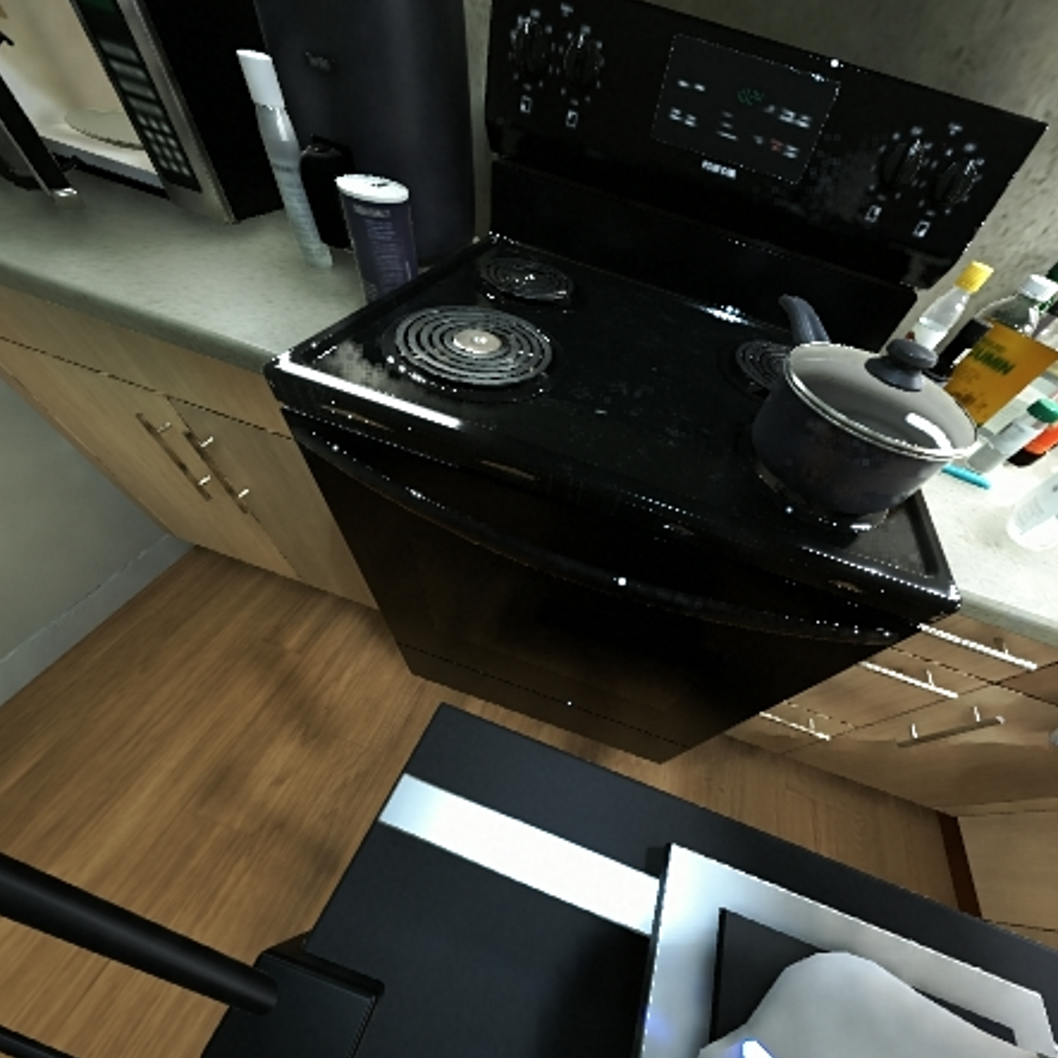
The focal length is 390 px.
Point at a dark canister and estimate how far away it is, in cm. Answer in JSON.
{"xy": [385, 261], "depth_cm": 55.7}
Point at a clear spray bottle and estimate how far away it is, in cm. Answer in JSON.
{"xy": [1047, 526], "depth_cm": 51.4}
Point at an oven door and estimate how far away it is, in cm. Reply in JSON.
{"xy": [614, 607], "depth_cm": 55.3}
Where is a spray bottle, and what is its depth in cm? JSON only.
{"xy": [283, 132], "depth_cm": 53.3}
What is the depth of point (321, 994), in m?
0.204
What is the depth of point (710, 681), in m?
0.639
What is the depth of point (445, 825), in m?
0.246
